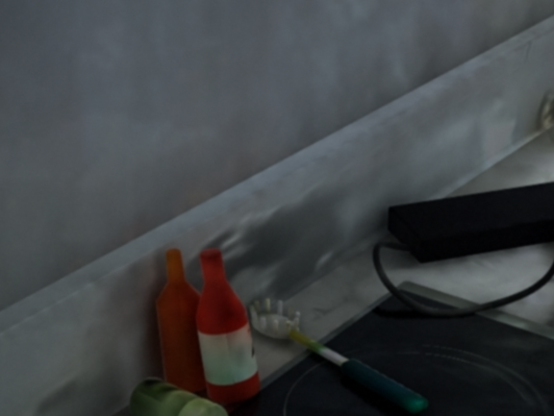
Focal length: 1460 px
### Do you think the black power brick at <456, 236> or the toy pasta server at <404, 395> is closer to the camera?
The toy pasta server.

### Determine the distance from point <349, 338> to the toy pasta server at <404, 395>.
10.3 centimeters.

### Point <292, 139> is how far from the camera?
112.1 centimeters.

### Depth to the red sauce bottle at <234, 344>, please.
97.1 centimeters.

